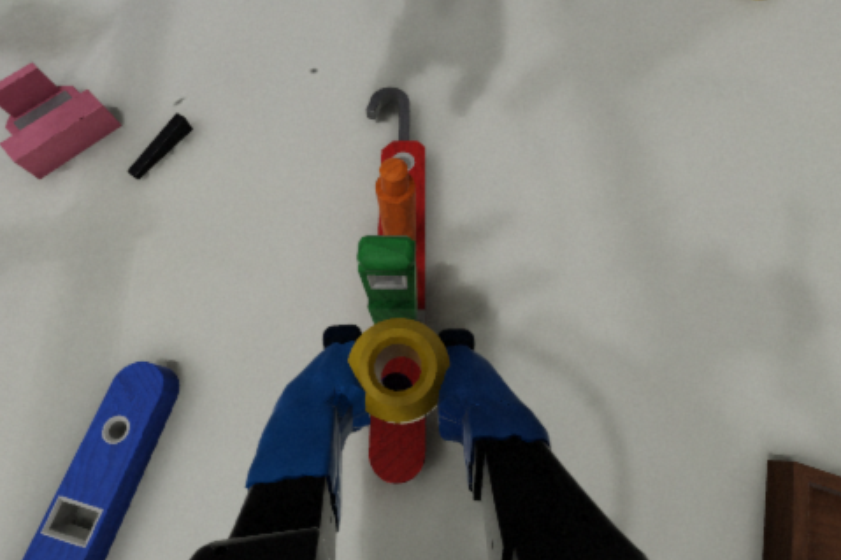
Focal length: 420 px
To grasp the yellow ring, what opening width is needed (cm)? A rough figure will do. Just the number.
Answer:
2
